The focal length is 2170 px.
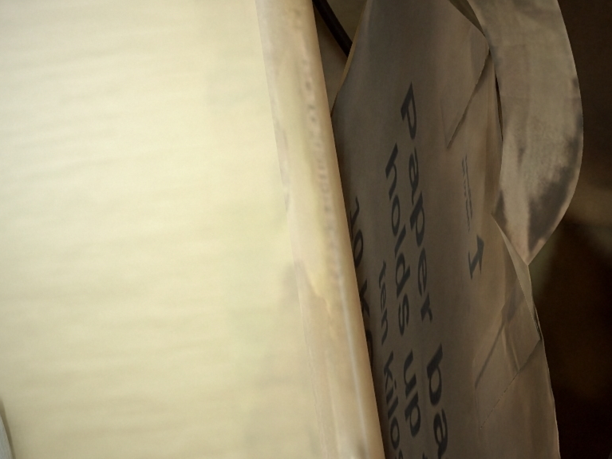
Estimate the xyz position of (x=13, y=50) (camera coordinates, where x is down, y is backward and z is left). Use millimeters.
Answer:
(-60, -733, 99)

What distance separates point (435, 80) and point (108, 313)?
14.9 centimetres

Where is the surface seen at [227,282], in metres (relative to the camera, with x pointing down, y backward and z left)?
(0.017, -0.701, 0.025)

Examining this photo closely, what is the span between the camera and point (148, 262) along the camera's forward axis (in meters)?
0.703

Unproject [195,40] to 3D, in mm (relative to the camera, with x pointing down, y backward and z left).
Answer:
(-64, -738, 38)

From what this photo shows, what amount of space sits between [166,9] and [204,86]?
3.2cm

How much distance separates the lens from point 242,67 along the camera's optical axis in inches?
28.90

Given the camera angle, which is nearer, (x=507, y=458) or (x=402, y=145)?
(x=507, y=458)

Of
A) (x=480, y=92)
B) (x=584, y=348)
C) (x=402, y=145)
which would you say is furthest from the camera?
(x=584, y=348)

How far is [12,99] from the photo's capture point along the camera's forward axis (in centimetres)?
72.6

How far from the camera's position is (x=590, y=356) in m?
1.025

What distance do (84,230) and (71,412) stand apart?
6.3 cm

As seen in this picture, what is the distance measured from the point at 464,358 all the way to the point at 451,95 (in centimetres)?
8.9

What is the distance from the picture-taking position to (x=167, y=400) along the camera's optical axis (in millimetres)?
684

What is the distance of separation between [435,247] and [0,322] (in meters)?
0.160

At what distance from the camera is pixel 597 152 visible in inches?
38.40

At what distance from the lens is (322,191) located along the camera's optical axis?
28.27 inches

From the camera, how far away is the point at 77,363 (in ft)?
2.257

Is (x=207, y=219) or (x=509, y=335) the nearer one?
(x=509, y=335)

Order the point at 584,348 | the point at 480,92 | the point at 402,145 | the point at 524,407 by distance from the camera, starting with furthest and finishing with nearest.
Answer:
the point at 584,348
the point at 402,145
the point at 480,92
the point at 524,407

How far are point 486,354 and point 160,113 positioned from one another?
5.38 inches

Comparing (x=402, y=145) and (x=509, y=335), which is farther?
(x=402, y=145)

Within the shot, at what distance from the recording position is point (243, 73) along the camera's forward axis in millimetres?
733
